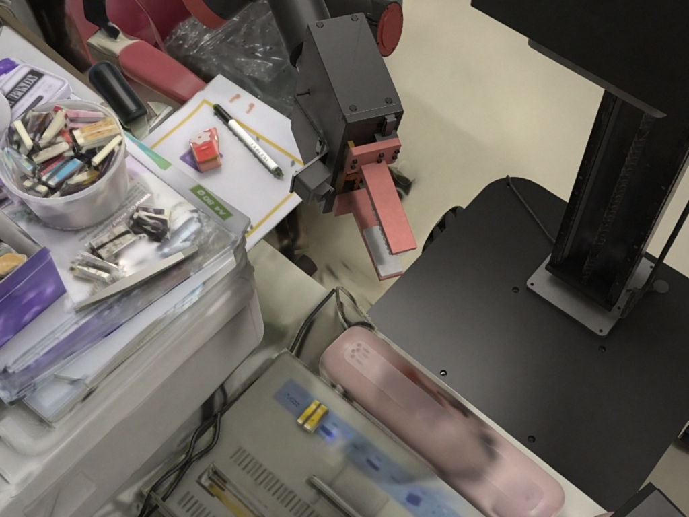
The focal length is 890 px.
Along the viewing direction, how far away is pixel (5, 103)? (in metres) Just the number.
Answer: 0.871
distance from pixel (525, 272) to pixel (231, 511)? (in metres) Just the number.
Answer: 0.826
From where this photo was taken, how far away is pixel (223, 447)? (in metres) Just the number.
Answer: 1.067
In this picture, how far from the camera is pixel (161, 464)? (in metres) Just the number.
Answer: 1.112
From where this photo was taken, how far away is pixel (231, 511)? (in metres) Just the number.
Answer: 1.055
